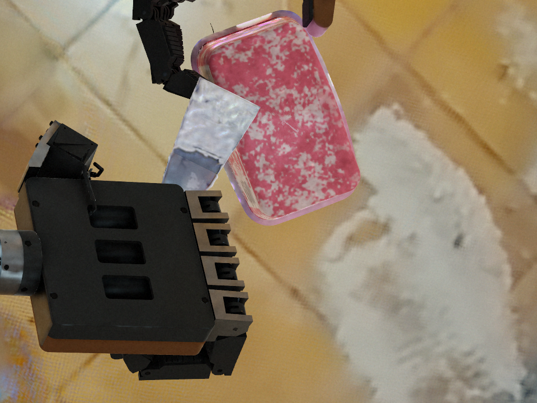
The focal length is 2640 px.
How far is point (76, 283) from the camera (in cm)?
179.2
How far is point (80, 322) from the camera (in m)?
1.77
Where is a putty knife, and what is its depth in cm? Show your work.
Location: (221, 121)
Edge pixels: (179, 129), (230, 154)
Apparent size = √((230 - 179)² + (154 - 129)²) = 57 px
Actual size ≈ 4.3 cm
Depth = focal length × actual size / apparent size = 2640 × 4.3 / 57 = 199.2 cm
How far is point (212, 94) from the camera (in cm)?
198.5
